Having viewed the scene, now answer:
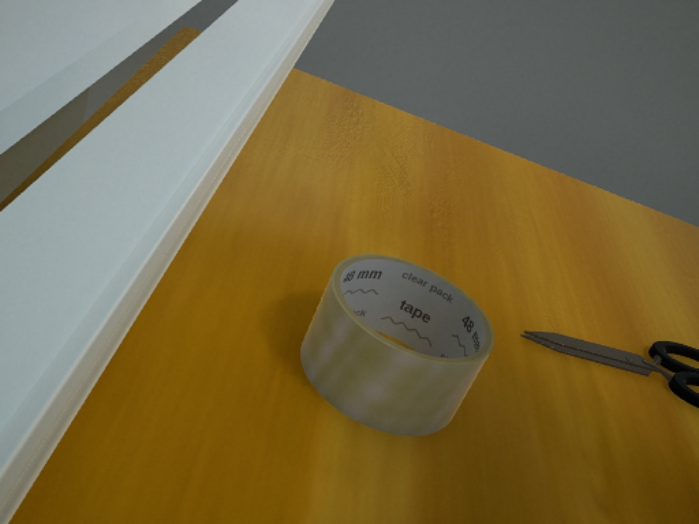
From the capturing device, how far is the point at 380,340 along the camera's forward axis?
0.367 meters

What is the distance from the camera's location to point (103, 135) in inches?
7.56

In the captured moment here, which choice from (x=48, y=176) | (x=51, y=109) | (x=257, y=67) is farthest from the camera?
(x=257, y=67)

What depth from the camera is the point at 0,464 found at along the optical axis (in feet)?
0.377

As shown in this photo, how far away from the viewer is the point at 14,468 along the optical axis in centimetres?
13.6

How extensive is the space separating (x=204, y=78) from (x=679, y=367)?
1.341 feet

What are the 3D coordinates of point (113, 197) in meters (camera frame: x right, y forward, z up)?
(-0.049, 0.174, 0.014)

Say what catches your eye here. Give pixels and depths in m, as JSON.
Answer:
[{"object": "clear tape roll", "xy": [376, 374], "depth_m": 0.374}, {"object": "scissors", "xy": [616, 355], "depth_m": 0.527}]

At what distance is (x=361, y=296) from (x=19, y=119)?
0.795 ft

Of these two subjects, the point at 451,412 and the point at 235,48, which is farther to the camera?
the point at 451,412

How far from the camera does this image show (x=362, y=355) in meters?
0.374

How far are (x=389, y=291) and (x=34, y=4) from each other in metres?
0.237

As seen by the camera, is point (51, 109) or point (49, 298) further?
point (51, 109)

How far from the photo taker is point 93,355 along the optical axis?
166 mm

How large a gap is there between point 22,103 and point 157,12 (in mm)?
119

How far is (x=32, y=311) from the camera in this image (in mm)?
137

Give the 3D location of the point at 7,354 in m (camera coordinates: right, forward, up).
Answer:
(-0.052, 0.127, -0.014)

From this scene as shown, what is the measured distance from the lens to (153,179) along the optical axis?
18.8 centimetres
